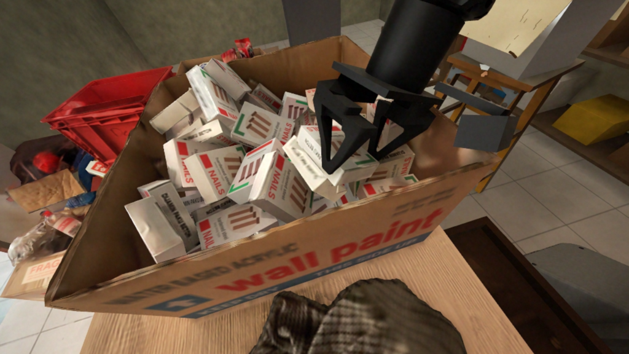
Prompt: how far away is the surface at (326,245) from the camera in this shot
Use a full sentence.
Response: The camera's distance to the surface at (326,245) comes out to 215mm.

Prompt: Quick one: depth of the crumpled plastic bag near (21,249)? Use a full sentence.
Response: The camera sees the crumpled plastic bag near (21,249) at a depth of 906mm.

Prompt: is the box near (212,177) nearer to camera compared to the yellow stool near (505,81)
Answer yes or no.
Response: yes

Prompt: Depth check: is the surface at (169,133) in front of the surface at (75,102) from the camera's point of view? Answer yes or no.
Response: yes

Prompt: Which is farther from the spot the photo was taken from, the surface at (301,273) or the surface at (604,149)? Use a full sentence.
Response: Of the surface at (301,273) and the surface at (604,149), the more remote from the camera is the surface at (604,149).

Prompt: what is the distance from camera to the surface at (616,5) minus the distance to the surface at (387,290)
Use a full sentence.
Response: The surface at (616,5) is farther from the camera than the surface at (387,290) by 225mm.

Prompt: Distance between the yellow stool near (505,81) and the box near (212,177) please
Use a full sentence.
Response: Measured in 3D, the distance from the yellow stool near (505,81) to the box near (212,177) is 920mm.

